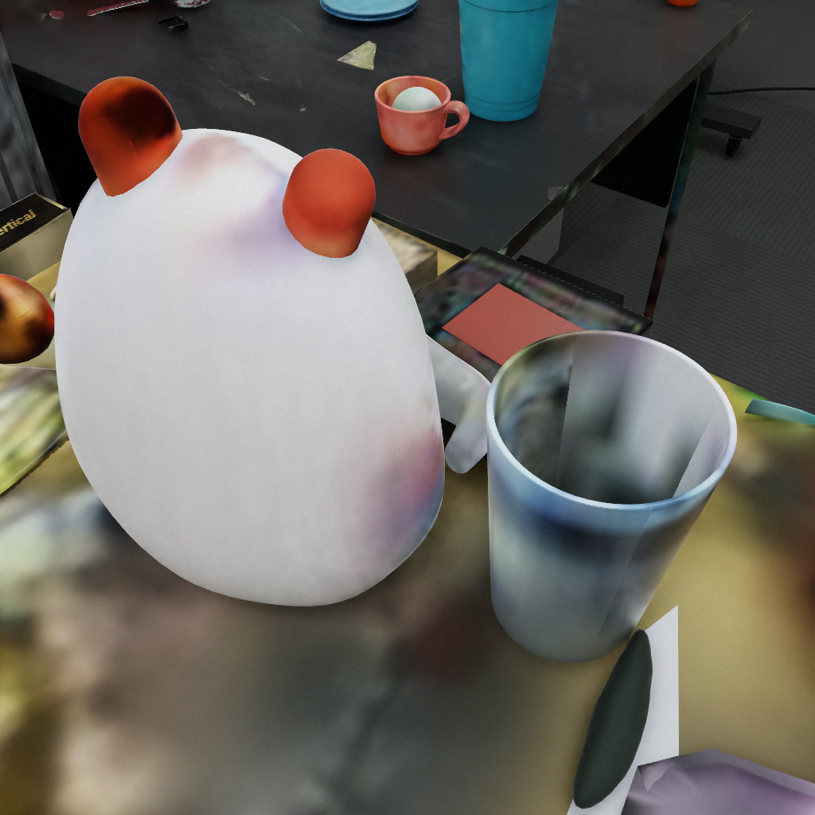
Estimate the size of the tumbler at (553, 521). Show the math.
Real size ≈ 13.7 cm
Endpoints: (497, 619), (657, 341)
Size in the image = √((657 − 497)² + (619 − 341)²) = 321 px
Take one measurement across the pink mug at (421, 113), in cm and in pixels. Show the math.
Real size ≈ 6.9 cm
Endpoints: (379, 121), (467, 105)
Size in the image = √((467 − 379)² + (121 − 105)²) = 89 px
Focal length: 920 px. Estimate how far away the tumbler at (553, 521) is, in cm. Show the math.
Distance from the camera = focal length × real size / size in the image = 920 × 13.7 / 321 = 39.3 cm
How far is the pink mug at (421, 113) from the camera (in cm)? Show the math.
Distance from the camera = focal length × real size / size in the image = 920 × 6.9 / 89 = 71.3 cm
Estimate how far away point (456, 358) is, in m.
0.420
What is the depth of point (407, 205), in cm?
67.9
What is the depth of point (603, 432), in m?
0.387
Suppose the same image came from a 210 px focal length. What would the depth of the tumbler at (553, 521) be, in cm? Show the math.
Distance from the camera = focal length × real size / size in the image = 210 × 13.7 / 321 = 9.0 cm
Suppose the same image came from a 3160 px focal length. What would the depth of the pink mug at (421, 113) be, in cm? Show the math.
Distance from the camera = focal length × real size / size in the image = 3160 × 6.9 / 89 = 245.0 cm
